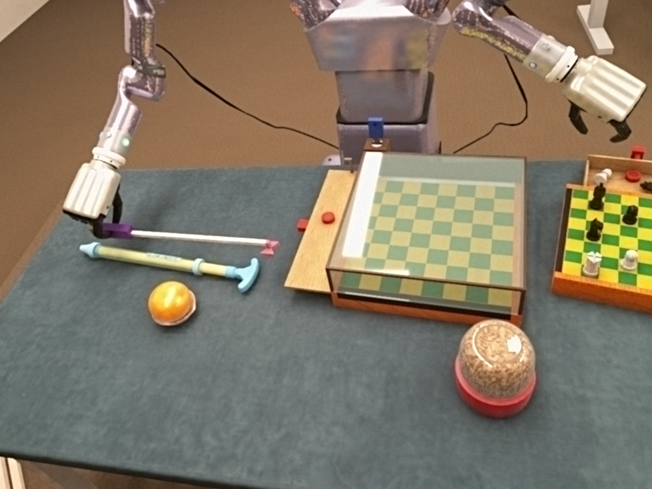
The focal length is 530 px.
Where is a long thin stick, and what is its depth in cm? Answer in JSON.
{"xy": [118, 229], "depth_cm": 106.4}
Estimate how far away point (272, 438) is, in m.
0.783
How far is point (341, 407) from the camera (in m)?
0.799
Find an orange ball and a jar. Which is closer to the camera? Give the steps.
Orange ball: at (173, 304), depth: about 93.3 cm
Jar: at (509, 369), depth: about 68.1 cm
Depths: 68.1 < 93.3
Answer: jar
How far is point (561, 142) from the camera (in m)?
2.218
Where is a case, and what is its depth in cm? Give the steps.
Pixel: (404, 226)
Opposite edges: (311, 215), (526, 243)
Span in pixels = sqrt((526 - 311)^2 + (243 - 215)^2) = 217 px
Actual span: about 40.2 cm
Distance from the camera = focal length * actual span / span in pixels = 530 * 40.2 / 217 = 98.2 cm
